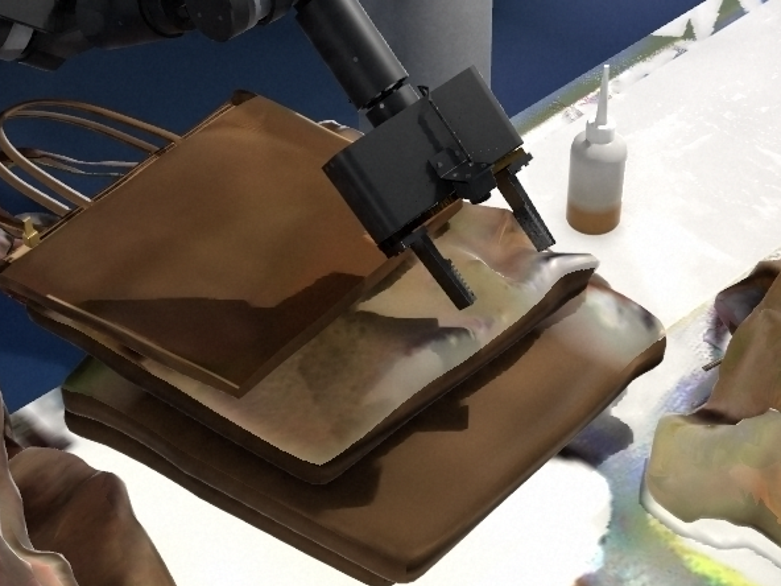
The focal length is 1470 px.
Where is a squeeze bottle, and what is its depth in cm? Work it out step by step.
Position in the image: (590, 164)
Edge pixels: (568, 173), (625, 177)
Size in pixels = sqrt((625 - 568)^2 + (177 - 173)^2) = 57 px
True size ≈ 5.6 cm
Distance = focal length * true size / size in pixels = 1470 * 5.6 / 57 = 144.4 cm
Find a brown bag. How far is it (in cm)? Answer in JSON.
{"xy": [242, 227], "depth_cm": 127.1}
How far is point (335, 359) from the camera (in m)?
1.204
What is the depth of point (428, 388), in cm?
117.7
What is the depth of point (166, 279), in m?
1.225
